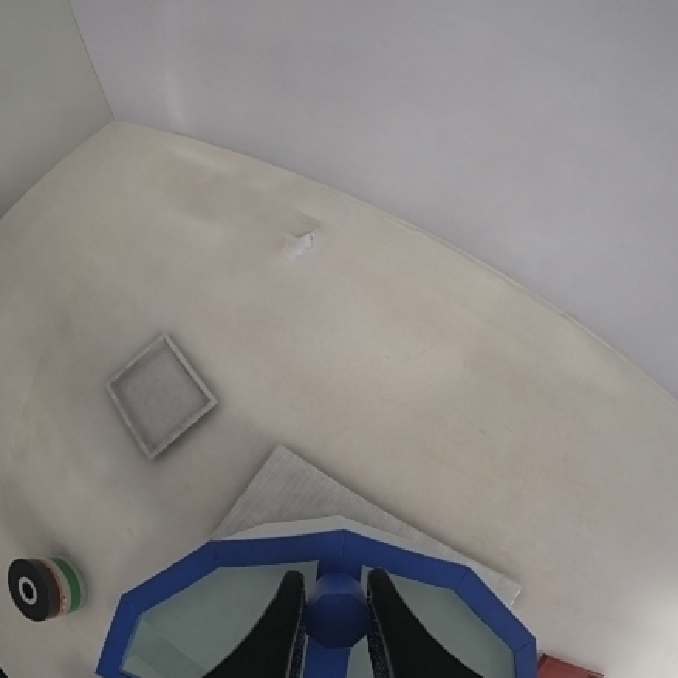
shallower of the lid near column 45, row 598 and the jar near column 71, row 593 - the lid
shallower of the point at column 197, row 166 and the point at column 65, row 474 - the point at column 65, row 474
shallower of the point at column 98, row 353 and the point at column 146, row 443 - the point at column 146, row 443
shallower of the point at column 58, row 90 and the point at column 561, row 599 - the point at column 561, row 599
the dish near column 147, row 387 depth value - 0.264 m
